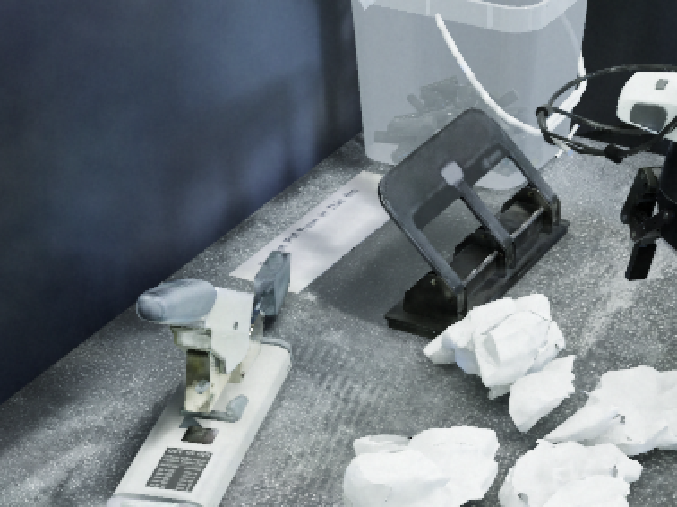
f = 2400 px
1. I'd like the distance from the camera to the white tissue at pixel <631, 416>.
Roughly 2.11 metres
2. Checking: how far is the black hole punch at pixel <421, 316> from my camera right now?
Roughly 2.32 metres
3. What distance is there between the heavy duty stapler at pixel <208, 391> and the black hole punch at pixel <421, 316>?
Roughly 0.30 metres
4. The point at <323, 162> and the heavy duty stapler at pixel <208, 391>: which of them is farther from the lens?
The point at <323, 162>
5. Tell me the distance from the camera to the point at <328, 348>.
Roughly 2.30 metres
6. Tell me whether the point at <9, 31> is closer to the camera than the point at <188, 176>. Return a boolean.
True
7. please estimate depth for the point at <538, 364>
Roughly 2.20 metres
